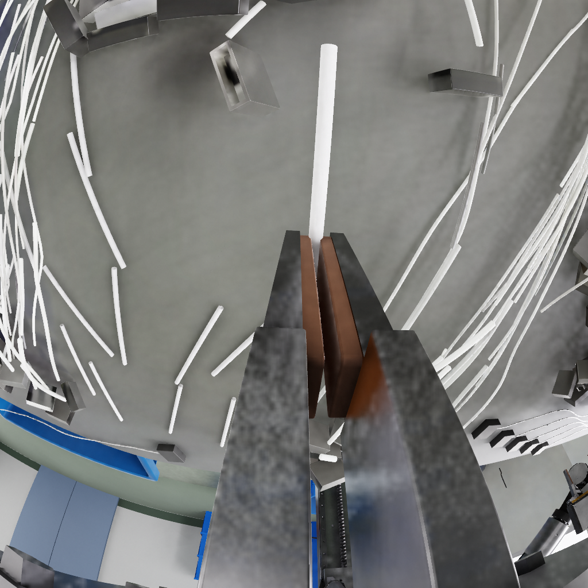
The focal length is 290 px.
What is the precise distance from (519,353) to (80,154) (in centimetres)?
36.7

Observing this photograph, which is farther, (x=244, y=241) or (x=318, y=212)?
(x=244, y=241)

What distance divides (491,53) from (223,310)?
224 mm

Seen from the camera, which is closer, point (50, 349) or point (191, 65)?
point (191, 65)

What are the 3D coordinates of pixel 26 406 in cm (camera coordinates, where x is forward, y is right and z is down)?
(28.8, -41.1, 17.3)

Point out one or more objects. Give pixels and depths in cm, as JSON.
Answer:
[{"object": "white tube", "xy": [319, 208], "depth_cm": 7.0}]

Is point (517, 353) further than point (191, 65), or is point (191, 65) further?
point (517, 353)

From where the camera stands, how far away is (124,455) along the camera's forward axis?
57.1cm

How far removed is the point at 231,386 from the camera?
0.22 metres

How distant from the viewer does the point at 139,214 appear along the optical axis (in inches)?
5.74

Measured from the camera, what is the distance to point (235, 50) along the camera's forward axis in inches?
3.14

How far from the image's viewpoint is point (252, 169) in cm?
13.5

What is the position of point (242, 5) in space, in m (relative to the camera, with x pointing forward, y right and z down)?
(0.063, -0.018, -0.098)

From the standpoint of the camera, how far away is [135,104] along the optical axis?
0.369ft

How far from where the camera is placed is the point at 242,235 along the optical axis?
154mm

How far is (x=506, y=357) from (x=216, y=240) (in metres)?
0.25

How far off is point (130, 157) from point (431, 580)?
0.18 meters

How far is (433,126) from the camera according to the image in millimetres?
119
